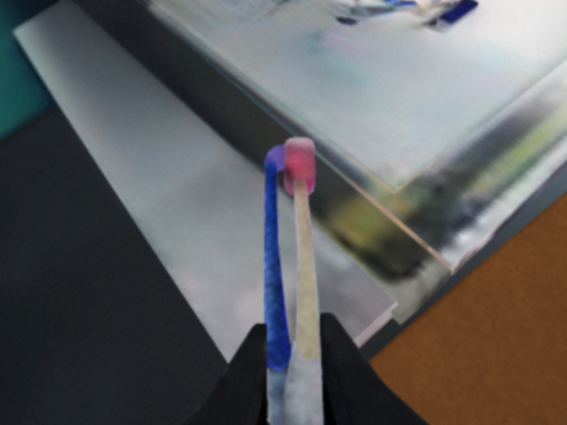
The distance between the lens and the long white plate at 168,142 is 31.2 cm.
The distance from the camera to the spot at pixel 474,314 is 21.1 cm.
Along the camera's viewing axis, the spot at pixel 395,421 is 6.4 cm out.
Seen from the camera, of the spot at pixel 402,419 and the spot at pixel 557,203 the further one is the spot at pixel 557,203.
The camera sees the spot at pixel 313,420 at a depth of 10.0 cm.
The camera is separated from the spot at pixel 273,153 by 13.2 cm.
The range from the camera to the spot at pixel 450,358 is 20.4 cm.
